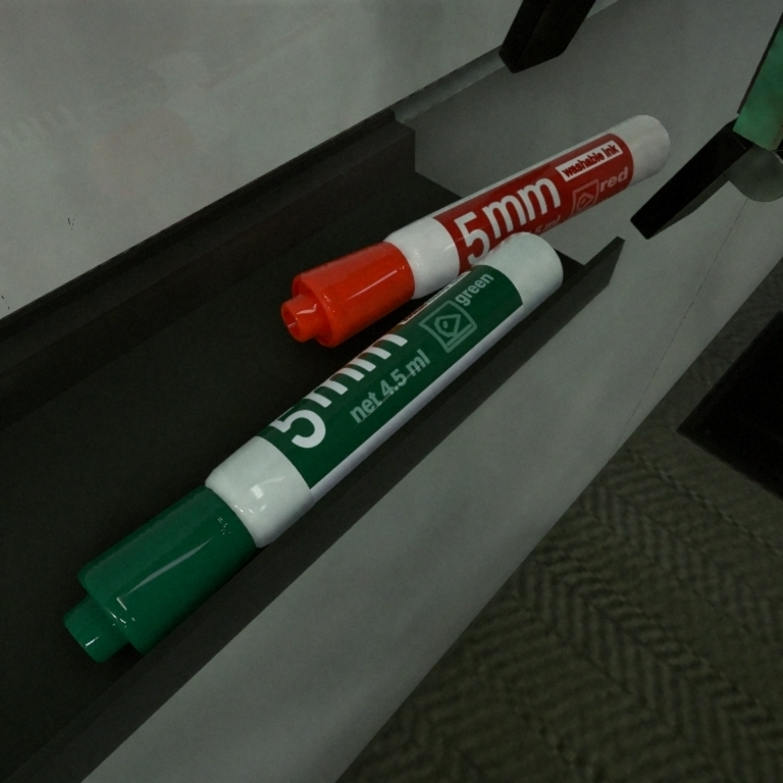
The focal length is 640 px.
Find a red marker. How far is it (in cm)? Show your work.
Location: (551, 191)
Edge pixels: (518, 172), (547, 230)
Size in the image = √((547 − 518)² + (230 − 172)²) = 65 px
True size ≈ 1.7 cm
Depth = focal length × true size ÷ size in the image = 640 × 1.7 ÷ 65 = 16.7 cm
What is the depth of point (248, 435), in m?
0.14
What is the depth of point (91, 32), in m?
0.12
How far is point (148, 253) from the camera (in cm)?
15.1
